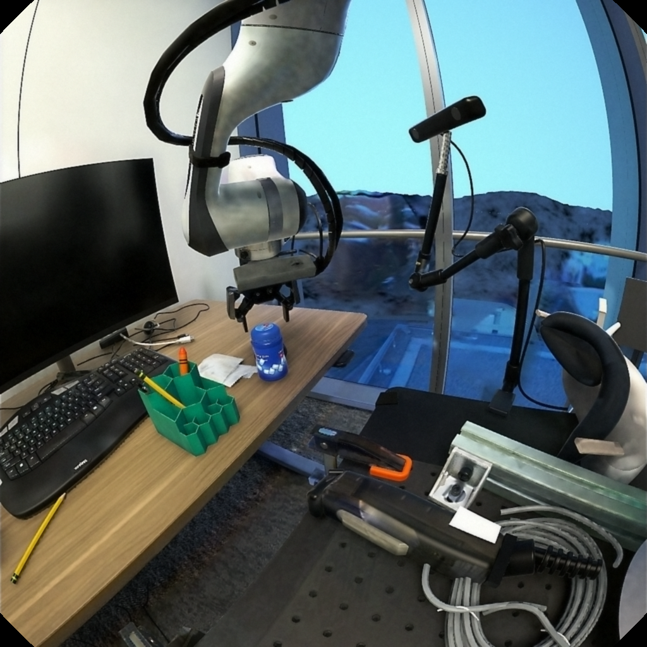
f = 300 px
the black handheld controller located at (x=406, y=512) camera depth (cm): 18.0
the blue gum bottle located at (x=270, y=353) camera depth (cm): 51.8
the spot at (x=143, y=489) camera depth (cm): 30.8
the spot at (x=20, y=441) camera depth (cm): 29.6
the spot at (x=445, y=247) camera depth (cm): 104.0
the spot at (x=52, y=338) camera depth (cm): 46.9
